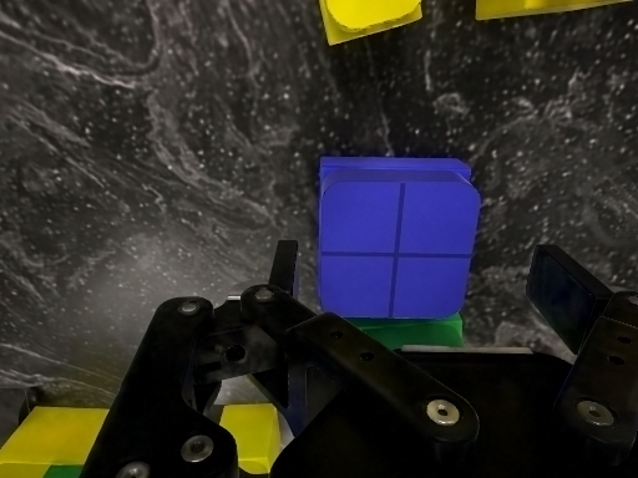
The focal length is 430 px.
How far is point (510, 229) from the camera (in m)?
0.206
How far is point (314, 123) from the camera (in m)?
0.187
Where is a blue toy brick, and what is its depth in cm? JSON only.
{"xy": [370, 206], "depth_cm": 16.3}
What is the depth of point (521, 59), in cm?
17.6
